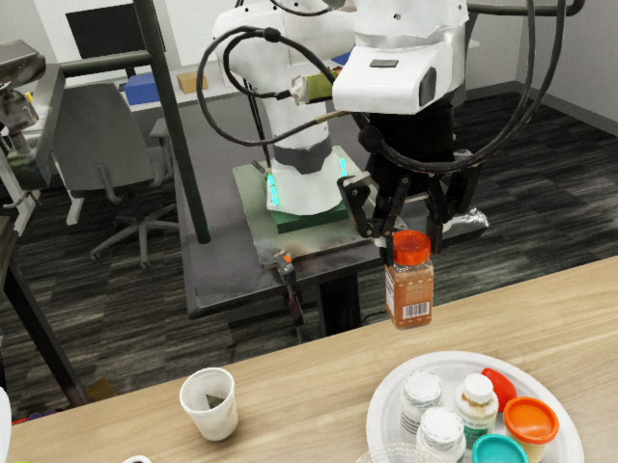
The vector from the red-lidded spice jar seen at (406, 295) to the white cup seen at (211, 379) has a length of 0.254 m.
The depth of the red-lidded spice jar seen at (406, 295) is 0.495 m.
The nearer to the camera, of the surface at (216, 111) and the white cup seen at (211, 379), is the white cup seen at (211, 379).
